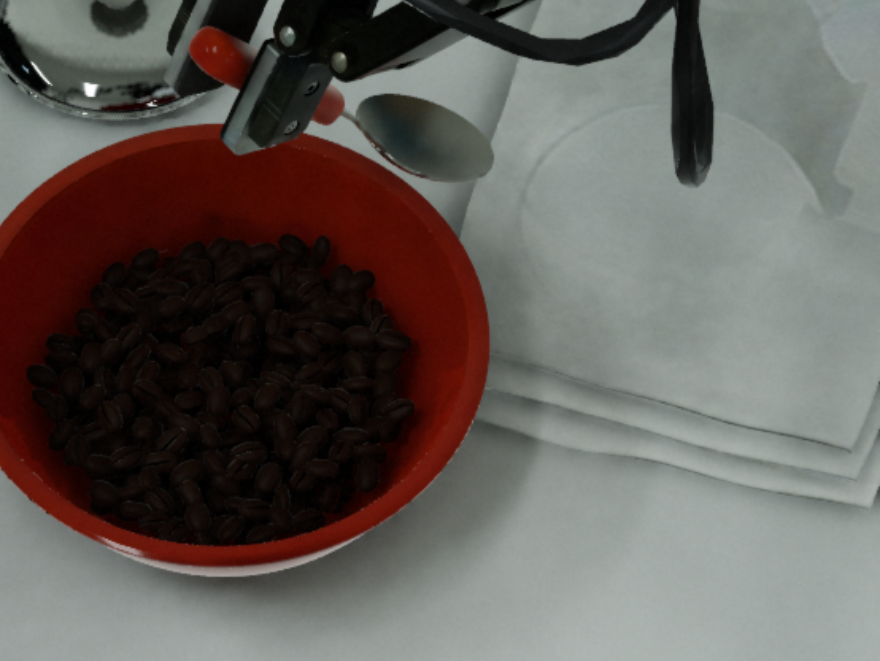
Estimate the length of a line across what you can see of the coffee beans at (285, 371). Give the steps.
Real size ≈ 3.0 cm
Endpoints: (236, 355), (324, 384)
Apparent size = √((324 − 236)² + (384 − 355)²) = 93 px
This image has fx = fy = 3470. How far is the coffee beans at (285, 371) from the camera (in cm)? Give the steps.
Depth = focal length × real size / apparent size = 3470 × 3.0 / 93 = 111.9 cm
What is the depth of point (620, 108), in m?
1.166
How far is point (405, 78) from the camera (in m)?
1.188
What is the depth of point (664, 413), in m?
1.102
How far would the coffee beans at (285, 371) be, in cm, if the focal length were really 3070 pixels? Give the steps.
Depth = focal length × real size / apparent size = 3070 × 3.0 / 93 = 99.0 cm
